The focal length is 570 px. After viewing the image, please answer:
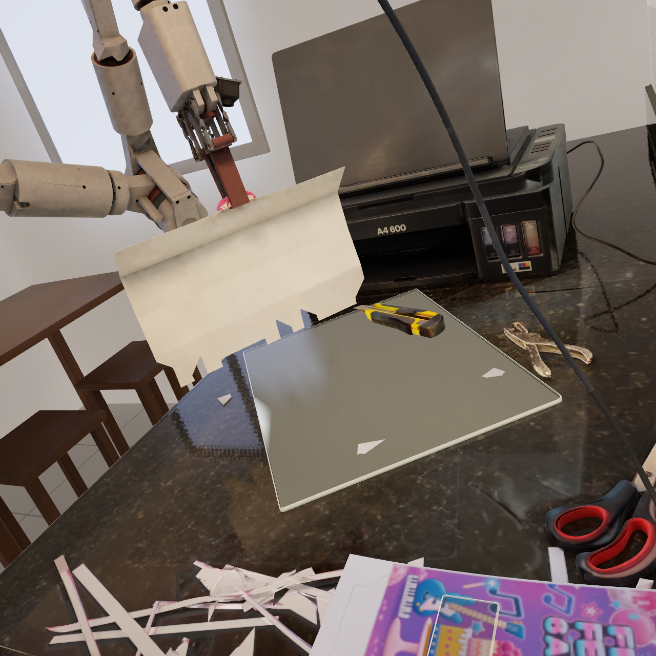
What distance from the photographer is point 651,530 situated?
1.309ft

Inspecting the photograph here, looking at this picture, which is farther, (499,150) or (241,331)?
(499,150)

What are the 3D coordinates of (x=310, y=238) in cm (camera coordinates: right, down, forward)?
(-2.3, -11.5, 72.8)

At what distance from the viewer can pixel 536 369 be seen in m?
0.621

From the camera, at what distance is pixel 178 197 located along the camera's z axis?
2.440ft

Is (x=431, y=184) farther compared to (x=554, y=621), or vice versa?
(x=431, y=184)

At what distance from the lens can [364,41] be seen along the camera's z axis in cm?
87.4

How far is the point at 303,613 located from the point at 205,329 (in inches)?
13.97

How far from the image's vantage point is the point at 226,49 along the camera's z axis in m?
1.877

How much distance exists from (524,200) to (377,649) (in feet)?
2.141

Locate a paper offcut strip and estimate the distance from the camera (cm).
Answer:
[217,597], 46.1 cm

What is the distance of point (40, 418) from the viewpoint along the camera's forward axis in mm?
2039

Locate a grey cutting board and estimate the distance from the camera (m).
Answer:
[336,401], 0.689 m

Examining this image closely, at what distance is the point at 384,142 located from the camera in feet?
2.963

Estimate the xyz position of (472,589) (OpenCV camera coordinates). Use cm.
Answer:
(9.0, 16.4, 35.6)

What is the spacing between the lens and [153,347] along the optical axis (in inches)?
25.88

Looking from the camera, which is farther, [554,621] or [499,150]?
[499,150]

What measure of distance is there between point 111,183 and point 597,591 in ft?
2.221

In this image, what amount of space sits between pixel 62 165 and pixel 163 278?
202 millimetres
